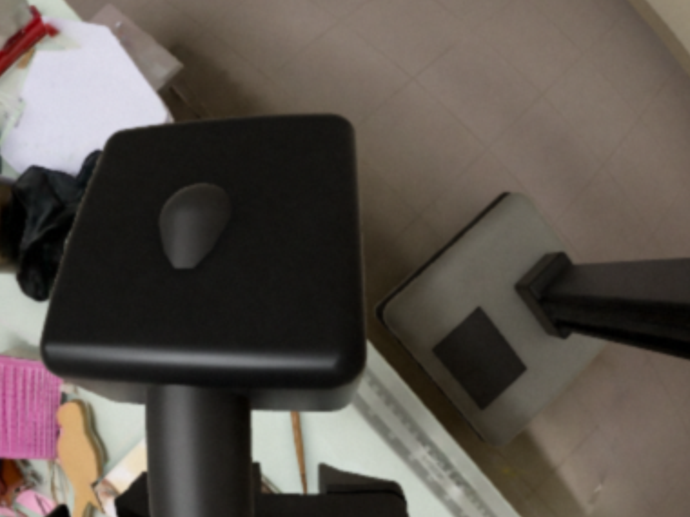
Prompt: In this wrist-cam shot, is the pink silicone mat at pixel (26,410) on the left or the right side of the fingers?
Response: left

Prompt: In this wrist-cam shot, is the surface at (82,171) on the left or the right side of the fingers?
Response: left

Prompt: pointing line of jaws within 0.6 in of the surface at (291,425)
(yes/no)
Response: No

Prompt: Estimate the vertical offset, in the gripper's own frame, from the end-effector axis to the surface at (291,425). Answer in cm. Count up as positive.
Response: -2.5

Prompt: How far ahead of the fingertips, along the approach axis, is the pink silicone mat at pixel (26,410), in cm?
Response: 11.0

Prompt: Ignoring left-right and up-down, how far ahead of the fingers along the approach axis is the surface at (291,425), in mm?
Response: 133

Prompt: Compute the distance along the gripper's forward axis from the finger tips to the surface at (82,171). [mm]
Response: 104

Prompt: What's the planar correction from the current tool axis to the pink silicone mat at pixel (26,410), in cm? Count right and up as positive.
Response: (-24.6, -2.3)

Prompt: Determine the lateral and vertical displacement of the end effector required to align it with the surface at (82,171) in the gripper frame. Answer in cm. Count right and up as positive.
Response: (-17.1, 17.2)

